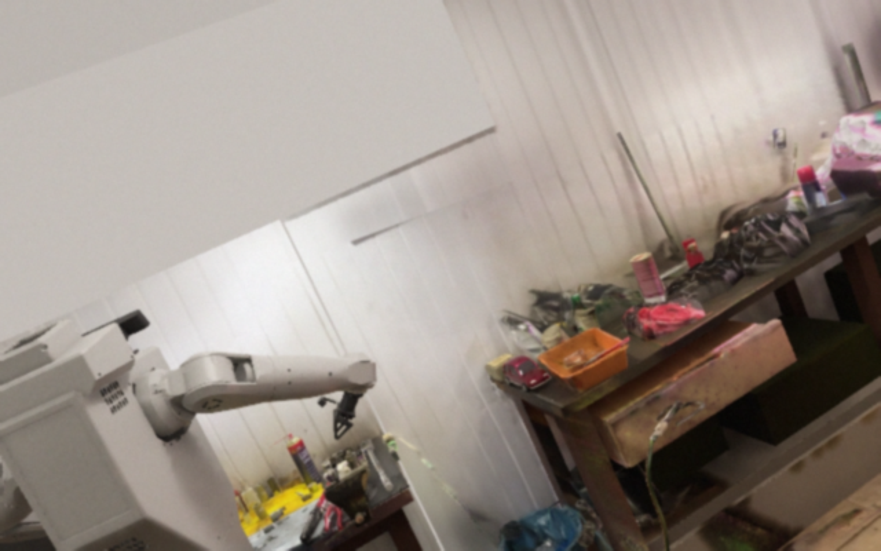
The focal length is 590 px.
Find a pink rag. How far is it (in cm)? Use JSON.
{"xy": [664, 312], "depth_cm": 211.4}
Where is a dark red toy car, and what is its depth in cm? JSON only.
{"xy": [526, 375], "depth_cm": 211.0}
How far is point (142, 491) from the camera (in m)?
1.155
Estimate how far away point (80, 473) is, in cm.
111.8
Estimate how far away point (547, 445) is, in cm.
230.4
